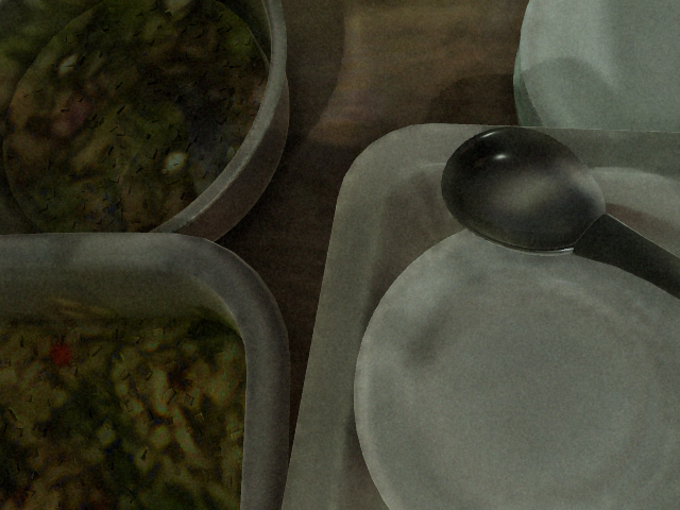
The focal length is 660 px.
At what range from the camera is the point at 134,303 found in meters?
0.258

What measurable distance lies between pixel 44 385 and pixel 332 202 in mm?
146

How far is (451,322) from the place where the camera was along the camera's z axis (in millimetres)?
189

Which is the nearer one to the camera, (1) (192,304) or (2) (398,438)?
(2) (398,438)

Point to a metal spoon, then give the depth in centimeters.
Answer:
[527, 204], 13.8 centimeters

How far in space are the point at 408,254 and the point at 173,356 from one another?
0.348ft

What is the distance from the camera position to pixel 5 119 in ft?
1.034

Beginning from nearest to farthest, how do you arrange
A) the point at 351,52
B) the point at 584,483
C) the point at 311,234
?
the point at 584,483 < the point at 311,234 < the point at 351,52

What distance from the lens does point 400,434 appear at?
17.9 cm

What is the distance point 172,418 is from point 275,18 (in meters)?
0.162

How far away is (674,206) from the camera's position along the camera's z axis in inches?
7.27

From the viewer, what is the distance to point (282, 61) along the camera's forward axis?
0.835 feet

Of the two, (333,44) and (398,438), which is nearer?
(398,438)

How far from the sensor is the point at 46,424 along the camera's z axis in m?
0.280

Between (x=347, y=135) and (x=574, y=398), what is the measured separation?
168 mm

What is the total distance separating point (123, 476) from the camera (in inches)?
10.52

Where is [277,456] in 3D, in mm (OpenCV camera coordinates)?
(-18, 60, 195)

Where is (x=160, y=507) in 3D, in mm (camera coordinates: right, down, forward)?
(-70, 99, 259)
